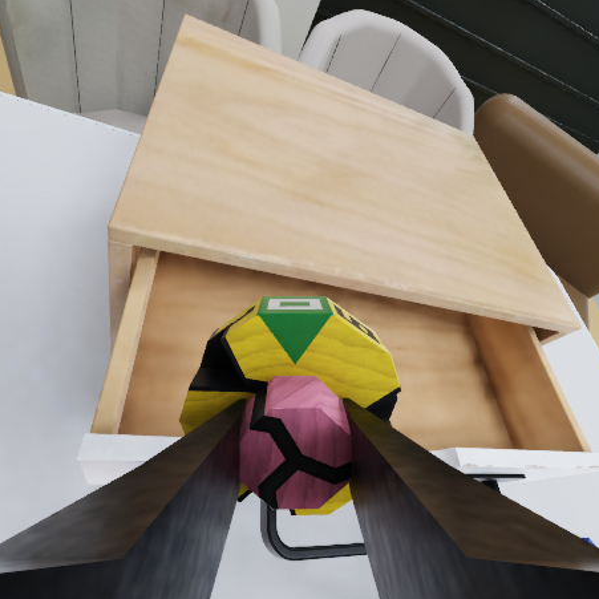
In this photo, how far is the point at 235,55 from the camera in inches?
11.69

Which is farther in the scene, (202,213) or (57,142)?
(57,142)

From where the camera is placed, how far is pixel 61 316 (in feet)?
1.089

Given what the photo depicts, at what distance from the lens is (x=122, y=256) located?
185 millimetres

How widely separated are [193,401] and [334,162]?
0.742 ft

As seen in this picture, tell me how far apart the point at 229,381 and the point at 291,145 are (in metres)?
0.212

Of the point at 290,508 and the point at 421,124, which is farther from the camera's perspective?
the point at 421,124

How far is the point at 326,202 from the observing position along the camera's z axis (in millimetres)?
240

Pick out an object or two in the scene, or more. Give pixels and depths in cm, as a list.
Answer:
- yellow wheel (279,376): 9.5 cm

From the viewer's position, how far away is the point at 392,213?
10.46 inches

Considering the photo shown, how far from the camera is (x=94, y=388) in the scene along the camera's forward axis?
315mm

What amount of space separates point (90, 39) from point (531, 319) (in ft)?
3.164

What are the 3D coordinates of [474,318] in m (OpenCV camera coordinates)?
(0.175, 0.017, 0.359)

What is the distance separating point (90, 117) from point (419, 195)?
2.907ft

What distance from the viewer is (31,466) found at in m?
0.274

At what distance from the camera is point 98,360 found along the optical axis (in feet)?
1.072

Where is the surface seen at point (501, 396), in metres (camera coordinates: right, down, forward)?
(0.178, 0.084, 0.322)

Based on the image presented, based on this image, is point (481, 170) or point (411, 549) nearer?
point (411, 549)
